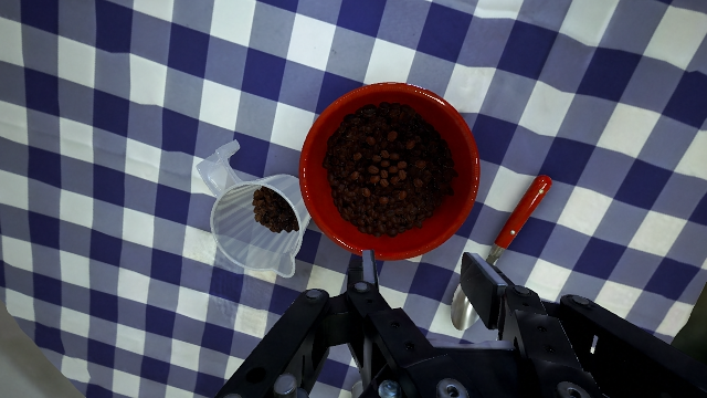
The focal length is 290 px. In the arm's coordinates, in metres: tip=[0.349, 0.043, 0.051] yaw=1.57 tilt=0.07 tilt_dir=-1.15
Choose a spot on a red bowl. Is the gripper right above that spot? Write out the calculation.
Red bowl: at (436, 236)
Where the gripper would land: (399, 196)
Offset right in the image: about 0.036 m
Offset up in the image: about -0.030 m
Image right, in the arm's axes = (cos(yaw), sin(yaw)) = (cos(1.57), sin(1.57)) = (0.001, 1.000)
Image up, in the arm's axes = (-sin(yaw), cos(yaw)) = (-1.000, 0.001)
Move = offset right * image right + offset up * image up = 0.036 * (0.001, 1.000) + (-0.030) * (-1.000, 0.001) = (0.030, 0.036) m
Target = tip + move = (0.349, 0.043) + (0.030, 0.036) = (0.379, 0.079) m
Length of the move = sqrt(0.030^2 + 0.036^2) = 0.047 m
Lined up (within 0.02 m)? 0.047 >= 0.02, so no
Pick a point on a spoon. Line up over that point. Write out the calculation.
Spoon: at (541, 184)
Where the gripper would land: (399, 196)
Offset right in the image: about 0.144 m
Offset up in the image: about 0.016 m
Image right, in the arm's axes = (cos(yaw), sin(yaw)) = (cos(1.57), sin(1.57)) = (0.001, 1.000)
Image up, in the arm's axes = (-sin(yaw), cos(yaw)) = (-1.000, 0.001)
Move = offset right * image right + offset up * image up = 0.144 * (0.001, 1.000) + 0.016 * (-1.000, 0.001) = (-0.016, 0.144) m
Target = tip + move = (0.349, 0.043) + (-0.016, 0.144) = (0.333, 0.187) m
Length of the move = sqrt((-0.016)^2 + 0.144^2) = 0.145 m
Lined up before the move (within 0.02 m)? 0.145 >= 0.02, so no
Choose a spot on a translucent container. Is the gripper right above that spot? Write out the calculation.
Translucent container: at (236, 229)
Where the gripper would land: (399, 196)
Offset right in the image: about -0.161 m
Offset up in the image: about -0.030 m
Image right, in the arm's axes = (cos(yaw), sin(yaw)) = (cos(1.57), sin(1.57)) = (0.001, 1.000)
Image up, in the arm's axes = (-sin(yaw), cos(yaw)) = (-1.000, 0.001)
Move = offset right * image right + offset up * image up = -0.161 * (0.001, 1.000) + (-0.030) * (-1.000, 0.001) = (0.030, -0.161) m
Target = tip + move = (0.349, 0.043) + (0.030, -0.161) = (0.379, -0.118) m
Length of the move = sqrt(0.030^2 + (-0.161)^2) = 0.164 m
Lined up (within 0.02 m)? 0.164 >= 0.02, so no
